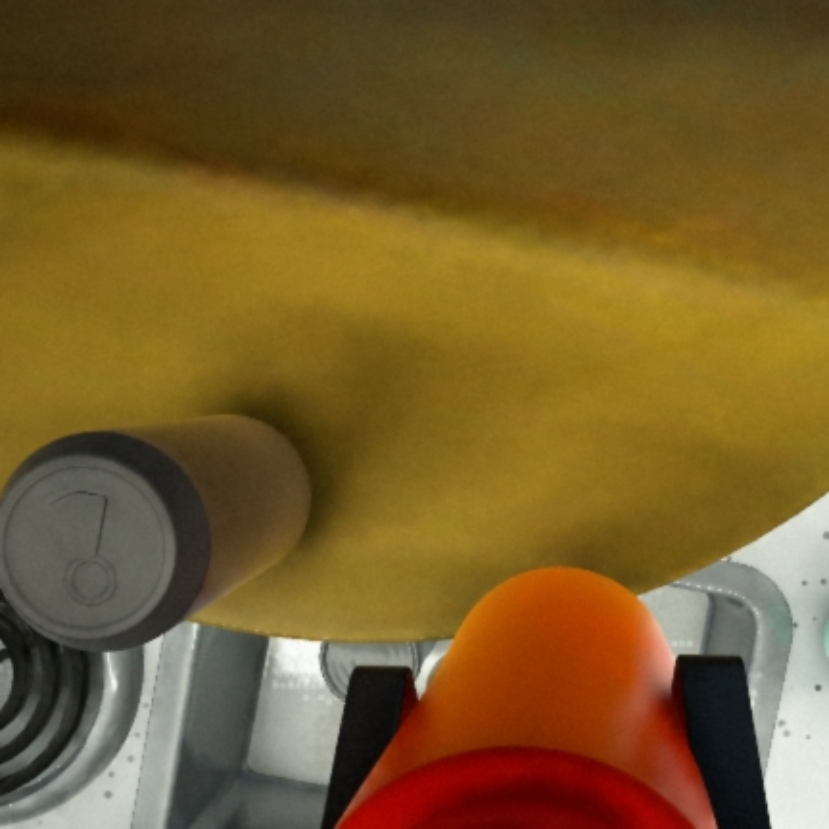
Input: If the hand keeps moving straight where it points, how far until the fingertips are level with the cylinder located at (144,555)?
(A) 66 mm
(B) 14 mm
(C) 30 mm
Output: B
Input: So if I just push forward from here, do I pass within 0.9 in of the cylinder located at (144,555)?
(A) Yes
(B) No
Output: B
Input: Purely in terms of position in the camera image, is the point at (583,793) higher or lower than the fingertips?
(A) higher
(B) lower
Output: B
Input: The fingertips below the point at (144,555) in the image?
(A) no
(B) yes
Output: B
